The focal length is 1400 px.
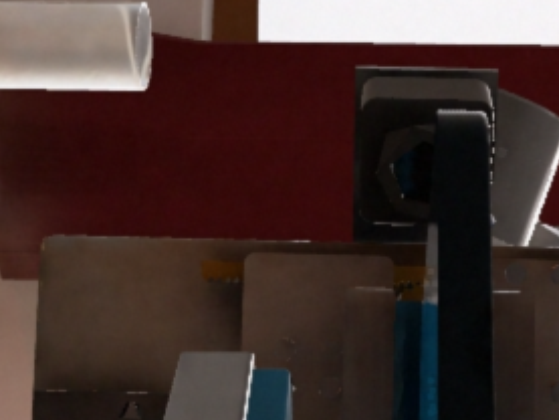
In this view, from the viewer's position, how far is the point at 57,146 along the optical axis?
1280 mm

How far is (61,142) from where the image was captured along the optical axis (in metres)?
1.278

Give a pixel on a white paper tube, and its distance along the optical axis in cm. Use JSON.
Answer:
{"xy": [31, 41], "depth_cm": 72.1}

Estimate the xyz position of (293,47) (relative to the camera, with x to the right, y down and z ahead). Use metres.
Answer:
(0.013, -0.148, 1.271)

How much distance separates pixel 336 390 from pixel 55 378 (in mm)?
55

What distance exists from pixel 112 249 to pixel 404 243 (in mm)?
57

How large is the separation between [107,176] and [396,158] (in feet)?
3.464

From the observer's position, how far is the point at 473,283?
0.120 meters

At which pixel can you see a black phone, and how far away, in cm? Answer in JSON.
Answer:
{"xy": [459, 215], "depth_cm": 12.3}

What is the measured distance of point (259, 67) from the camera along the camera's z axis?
1285mm

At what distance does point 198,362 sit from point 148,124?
1.160m

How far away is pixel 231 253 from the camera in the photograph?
26.3cm

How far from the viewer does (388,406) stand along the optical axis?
165mm

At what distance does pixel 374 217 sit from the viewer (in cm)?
25.5

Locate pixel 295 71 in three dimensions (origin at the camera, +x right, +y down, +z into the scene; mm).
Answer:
(15, -127, 1285)

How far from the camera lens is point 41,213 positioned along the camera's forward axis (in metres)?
1.292

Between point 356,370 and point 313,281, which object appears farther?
point 313,281
